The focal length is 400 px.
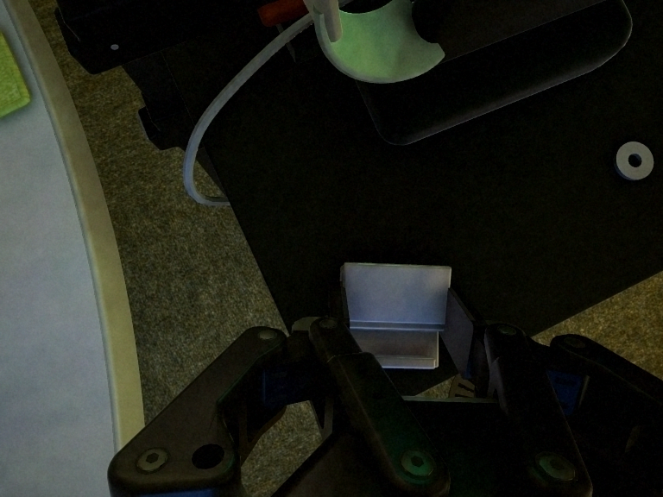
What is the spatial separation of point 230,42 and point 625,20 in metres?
0.17

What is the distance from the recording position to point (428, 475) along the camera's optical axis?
69mm

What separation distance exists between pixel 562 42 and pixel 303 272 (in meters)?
0.15

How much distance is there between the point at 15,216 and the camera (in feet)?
0.66

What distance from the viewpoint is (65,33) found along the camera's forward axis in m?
0.16

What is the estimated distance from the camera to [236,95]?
0.19 metres

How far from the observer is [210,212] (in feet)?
3.04

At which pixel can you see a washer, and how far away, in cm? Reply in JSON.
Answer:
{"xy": [628, 174], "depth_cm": 19.7}

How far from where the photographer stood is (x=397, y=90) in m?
0.16

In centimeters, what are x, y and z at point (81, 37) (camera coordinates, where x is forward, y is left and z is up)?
(15.4, 9.5, 8.0)

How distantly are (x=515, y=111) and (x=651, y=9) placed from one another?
9.3cm

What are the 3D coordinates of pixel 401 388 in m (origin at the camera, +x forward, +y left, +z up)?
(0.185, -0.032, -0.064)

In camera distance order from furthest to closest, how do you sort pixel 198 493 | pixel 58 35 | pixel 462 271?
1. pixel 58 35
2. pixel 462 271
3. pixel 198 493

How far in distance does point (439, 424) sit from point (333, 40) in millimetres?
103

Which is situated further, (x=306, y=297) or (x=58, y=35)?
(x=58, y=35)

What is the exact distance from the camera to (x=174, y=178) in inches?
36.69

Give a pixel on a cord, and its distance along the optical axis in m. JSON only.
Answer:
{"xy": [230, 91], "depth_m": 0.171}

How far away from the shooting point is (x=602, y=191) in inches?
7.81

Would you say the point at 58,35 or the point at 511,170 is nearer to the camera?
the point at 511,170
